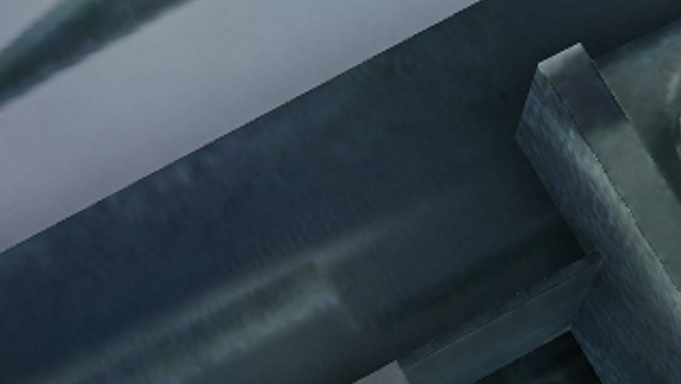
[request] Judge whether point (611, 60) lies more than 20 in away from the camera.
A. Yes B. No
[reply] B
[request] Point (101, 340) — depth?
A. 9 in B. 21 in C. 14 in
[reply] C
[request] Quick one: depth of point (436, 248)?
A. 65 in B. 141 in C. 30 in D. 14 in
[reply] D
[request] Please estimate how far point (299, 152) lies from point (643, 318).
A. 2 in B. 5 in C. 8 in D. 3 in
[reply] A
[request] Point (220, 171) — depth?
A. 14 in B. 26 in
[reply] A
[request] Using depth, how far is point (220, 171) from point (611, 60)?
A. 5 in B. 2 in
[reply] B
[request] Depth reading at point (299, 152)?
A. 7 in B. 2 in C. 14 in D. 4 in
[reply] C
